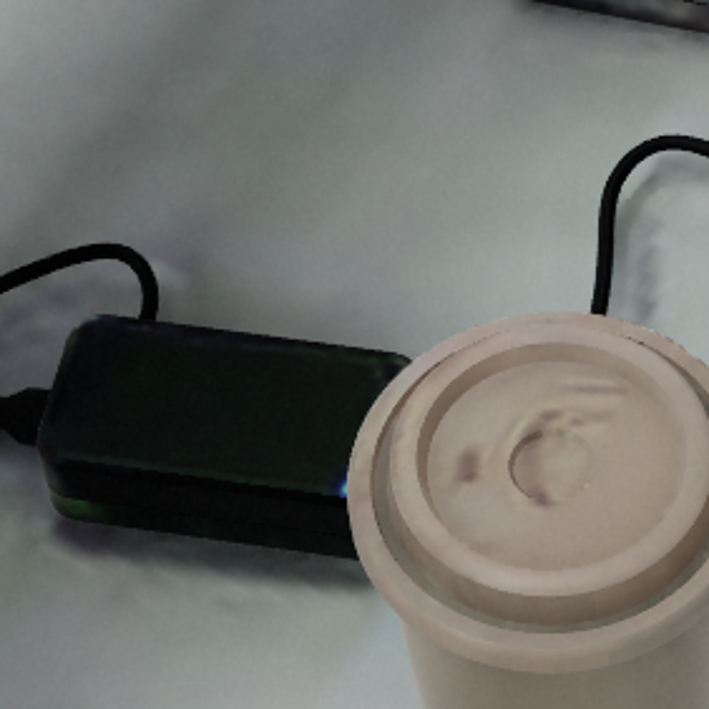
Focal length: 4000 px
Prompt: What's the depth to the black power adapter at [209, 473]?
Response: 38.4 inches

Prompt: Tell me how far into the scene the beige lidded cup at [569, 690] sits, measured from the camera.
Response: 32.4 inches

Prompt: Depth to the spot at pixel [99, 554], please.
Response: 39.5 inches

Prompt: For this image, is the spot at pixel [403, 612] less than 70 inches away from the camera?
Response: yep

